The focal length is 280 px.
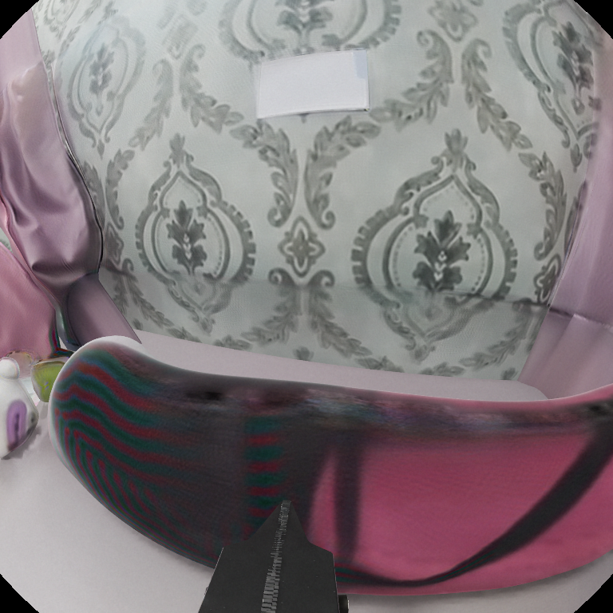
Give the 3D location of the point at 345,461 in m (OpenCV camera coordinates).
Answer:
(0.021, 0.084, 0.135)

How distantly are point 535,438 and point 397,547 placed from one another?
109 mm

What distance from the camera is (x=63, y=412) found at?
0.155 meters

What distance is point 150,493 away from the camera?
124mm

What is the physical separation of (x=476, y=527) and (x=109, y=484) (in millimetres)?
229

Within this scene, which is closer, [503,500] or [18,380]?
[503,500]

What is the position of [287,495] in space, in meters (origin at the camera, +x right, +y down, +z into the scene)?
(-0.010, 0.099, 0.124)

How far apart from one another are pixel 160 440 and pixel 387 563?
15.2 centimetres

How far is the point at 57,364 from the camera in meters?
0.326

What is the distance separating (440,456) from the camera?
13.1cm

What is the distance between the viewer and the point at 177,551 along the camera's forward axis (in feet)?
0.401

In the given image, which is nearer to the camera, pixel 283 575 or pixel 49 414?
pixel 283 575

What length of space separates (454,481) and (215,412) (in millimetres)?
144

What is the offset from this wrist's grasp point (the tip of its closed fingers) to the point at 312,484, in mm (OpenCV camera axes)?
(10, 27, 47)

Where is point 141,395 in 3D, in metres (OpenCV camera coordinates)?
(-0.118, 0.064, 0.170)

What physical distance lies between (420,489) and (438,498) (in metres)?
0.012

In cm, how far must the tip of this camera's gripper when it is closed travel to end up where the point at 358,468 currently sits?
6.5

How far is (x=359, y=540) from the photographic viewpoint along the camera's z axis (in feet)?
0.370

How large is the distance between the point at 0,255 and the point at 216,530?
17.47 inches

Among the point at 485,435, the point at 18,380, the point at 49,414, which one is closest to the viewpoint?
the point at 485,435

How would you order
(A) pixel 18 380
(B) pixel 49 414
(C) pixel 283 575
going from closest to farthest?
(C) pixel 283 575 → (B) pixel 49 414 → (A) pixel 18 380

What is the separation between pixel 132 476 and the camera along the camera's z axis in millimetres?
130

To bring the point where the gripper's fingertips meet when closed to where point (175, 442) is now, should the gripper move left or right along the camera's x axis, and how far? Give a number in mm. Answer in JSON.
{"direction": "left", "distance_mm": 71}

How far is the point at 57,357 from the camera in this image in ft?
1.156

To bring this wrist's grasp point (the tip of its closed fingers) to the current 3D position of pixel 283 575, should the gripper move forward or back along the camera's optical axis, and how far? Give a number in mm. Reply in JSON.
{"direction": "back", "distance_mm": 43}

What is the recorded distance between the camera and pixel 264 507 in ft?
0.391

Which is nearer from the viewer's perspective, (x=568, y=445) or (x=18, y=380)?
(x=568, y=445)
